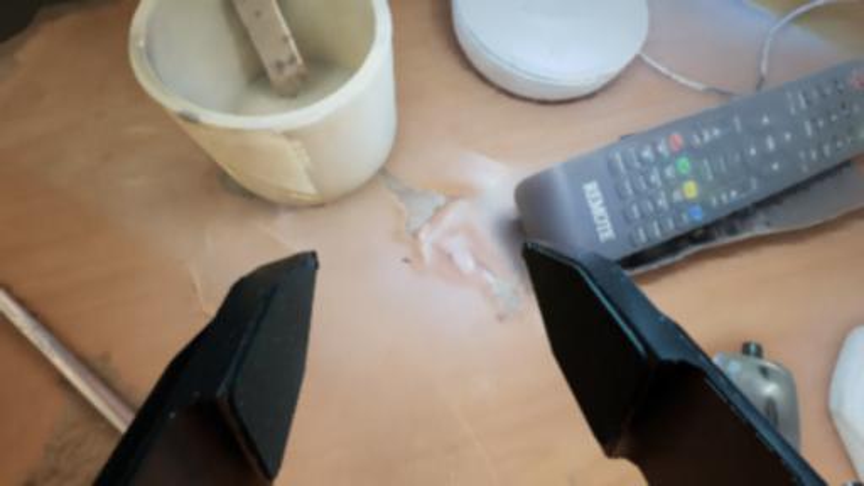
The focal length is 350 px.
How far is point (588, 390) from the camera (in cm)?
7.2
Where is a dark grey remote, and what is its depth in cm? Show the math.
Position in the image: (672, 186)
Endpoints: (683, 116), (722, 217)
Size in the image = √((722 - 683)² + (217 - 116)²) = 108 px
Real size ≈ 5.0 cm
Distance from the camera = focal length × real size / size in the image = 350 × 5.0 / 108 = 16.2 cm
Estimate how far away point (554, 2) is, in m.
0.20
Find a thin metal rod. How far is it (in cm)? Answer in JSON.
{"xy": [85, 378], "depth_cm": 15.3}
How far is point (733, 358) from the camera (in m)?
0.17
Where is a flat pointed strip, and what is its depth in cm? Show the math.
Position in the image: (275, 32)
Endpoints: (258, 52), (291, 36)
Size in the image = √((291 - 258)² + (52 - 36)²) = 37 px
Real size ≈ 1.9 cm
Distance from the camera = focal length × real size / size in the image = 350 × 1.9 / 37 = 18.0 cm
